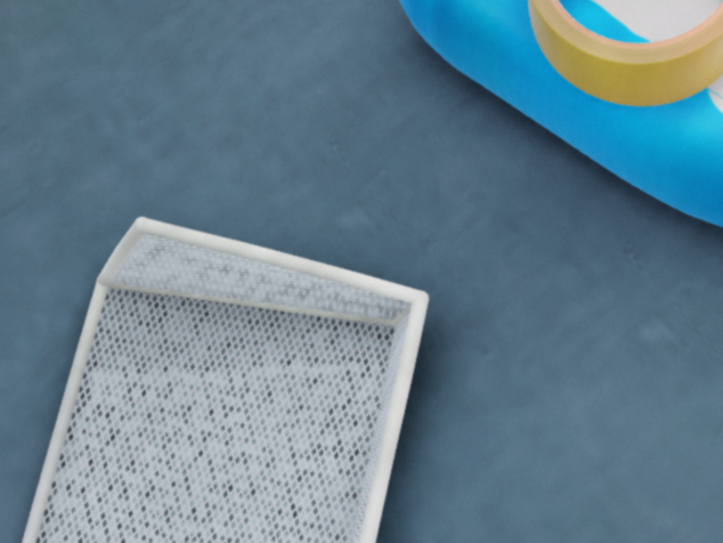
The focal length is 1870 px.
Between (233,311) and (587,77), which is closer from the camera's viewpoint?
(587,77)

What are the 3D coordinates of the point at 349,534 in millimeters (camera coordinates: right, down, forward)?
(-5, 113, 806)

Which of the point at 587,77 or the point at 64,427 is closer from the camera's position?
the point at 587,77

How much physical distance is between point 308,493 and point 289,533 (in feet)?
0.063

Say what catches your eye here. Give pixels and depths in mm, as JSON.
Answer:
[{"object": "white basket tray", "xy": [278, 405], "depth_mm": 831}]

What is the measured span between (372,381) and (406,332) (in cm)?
3.9

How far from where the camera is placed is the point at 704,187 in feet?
2.592

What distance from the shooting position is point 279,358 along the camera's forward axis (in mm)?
839

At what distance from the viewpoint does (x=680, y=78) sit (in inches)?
30.00

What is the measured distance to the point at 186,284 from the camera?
0.843m

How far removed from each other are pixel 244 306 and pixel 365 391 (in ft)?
0.229

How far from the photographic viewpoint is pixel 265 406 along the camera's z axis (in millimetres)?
832

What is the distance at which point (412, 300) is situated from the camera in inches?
31.67

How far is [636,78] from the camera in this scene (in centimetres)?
75.7

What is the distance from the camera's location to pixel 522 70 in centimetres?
81.5

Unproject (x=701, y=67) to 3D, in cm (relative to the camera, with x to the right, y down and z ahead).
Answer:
(13.9, -8.3, 76.2)

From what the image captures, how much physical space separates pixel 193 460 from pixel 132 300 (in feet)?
0.270
